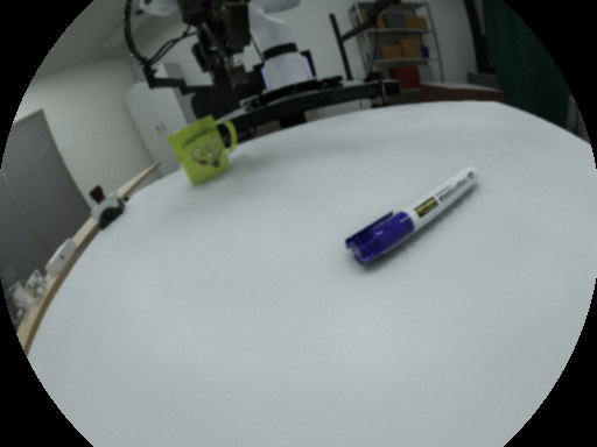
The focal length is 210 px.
How far does the emergency stop button box at pixel (110, 208) lie from the point of view of this shot? Use mm.
Answer: 360
Would the white marker at pixel (429, 211) be more than 60 mm from the camera in this shot? True or false?
Answer: True.
What's the straight distance from the white box at pixel (64, 256) over to the emergency stop button box at pixel (110, 208)? Use mm.
Answer: 600
distance from camera to the green cup at pixel (202, 167)? Use mm.
Answer: 294
Guess how far the spot at pixel (204, 203) is from the lens. Use mm.
Answer: 243
distance from camera to the spot at pixel (353, 186)? Use mm.
Answer: 174
Estimate the camera's range to the white box at pixel (64, 256). Use mm.
Answer: 484
